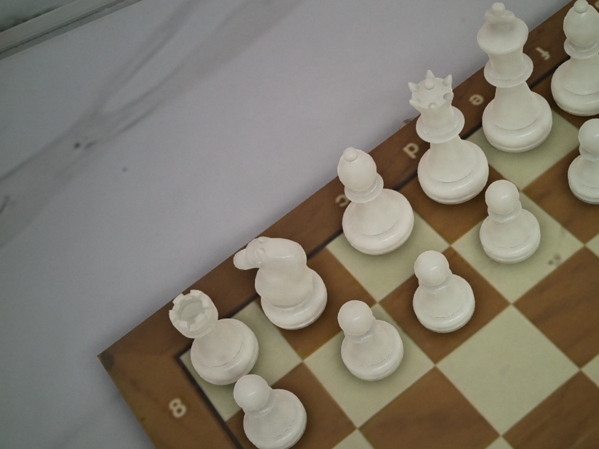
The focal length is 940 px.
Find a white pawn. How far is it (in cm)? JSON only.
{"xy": [281, 412], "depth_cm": 23.0}
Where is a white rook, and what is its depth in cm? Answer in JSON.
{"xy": [230, 348], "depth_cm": 24.4}
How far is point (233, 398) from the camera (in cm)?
24.6
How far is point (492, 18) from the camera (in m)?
0.23
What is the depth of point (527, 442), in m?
0.22
